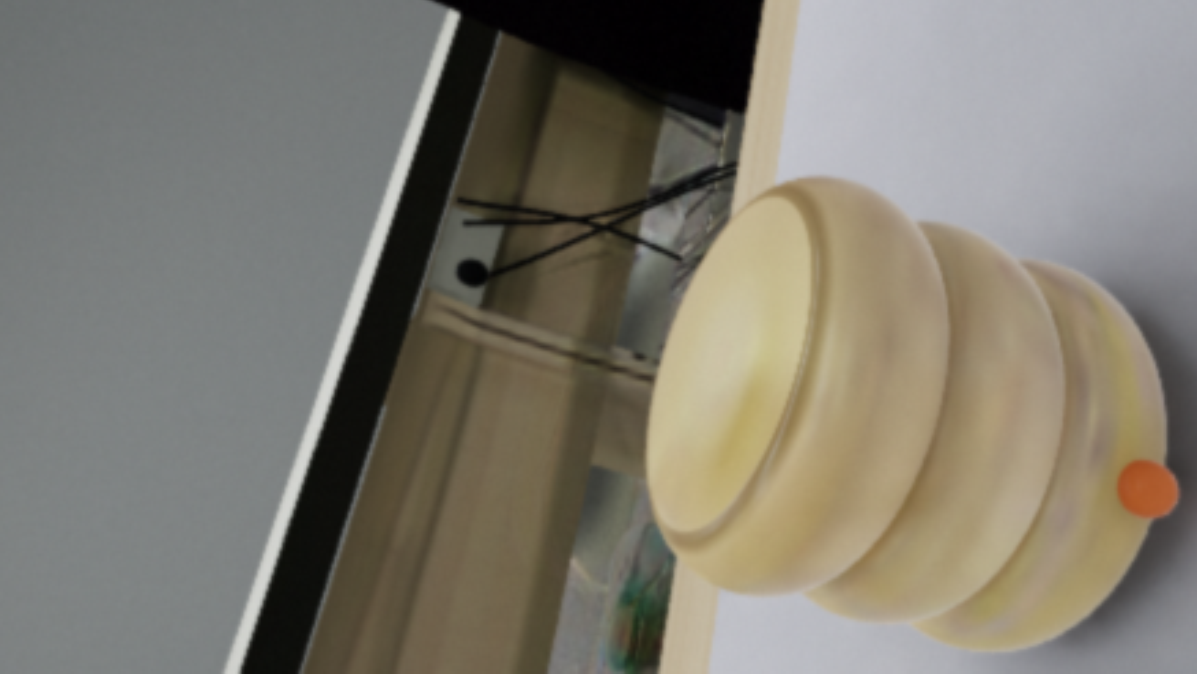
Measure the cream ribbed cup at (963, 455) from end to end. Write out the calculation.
Actual size ≈ 12.5 cm
Edges: (668, 335), (1147, 531)
Apparent size = √((1147 − 668)² + (531 − 335)²) = 518 px
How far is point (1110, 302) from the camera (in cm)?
25.8
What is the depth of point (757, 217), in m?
0.266
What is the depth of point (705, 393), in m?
0.259
